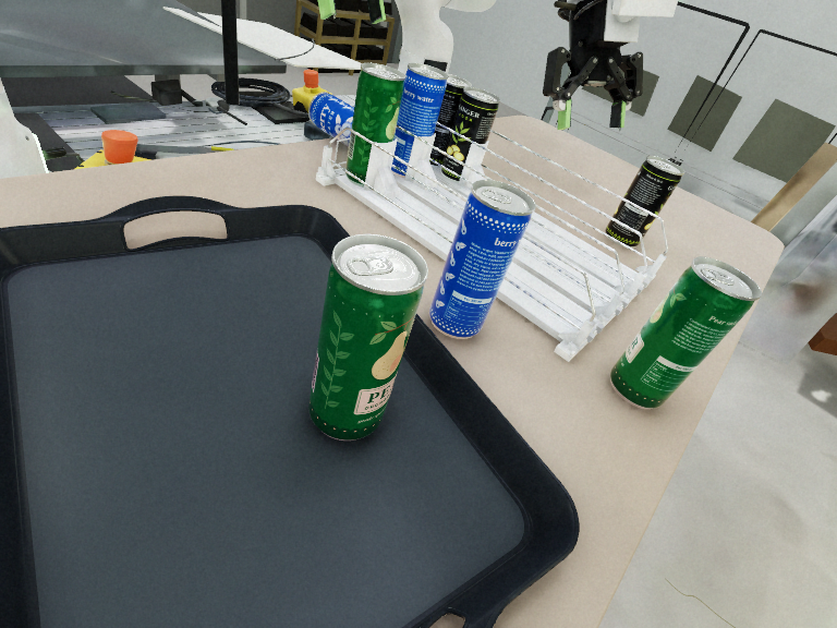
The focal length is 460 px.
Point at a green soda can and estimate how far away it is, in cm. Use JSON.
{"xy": [372, 319], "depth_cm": 23.8}
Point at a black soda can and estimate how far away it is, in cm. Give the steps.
Position in the image: (657, 181)
Edges: (636, 173), (672, 193)
Size in pixels = √((672 - 636)² + (193 - 173)²) = 41 px
Actual size ≈ 5.3 cm
Distance = focal length · actual size / size in pixels = 460 · 5.3 / 41 = 59.5 cm
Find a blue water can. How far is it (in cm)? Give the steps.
Position in the image: (474, 251)
Edges: (445, 335), (508, 184)
Size in pixels = √((508 - 445)² + (335 - 184)²) = 164 px
Actual size ≈ 13.9 cm
Distance = focal length · actual size / size in pixels = 460 · 13.9 / 164 = 39.0 cm
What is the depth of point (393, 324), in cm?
24.4
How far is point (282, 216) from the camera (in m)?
0.471
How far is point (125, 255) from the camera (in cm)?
39.4
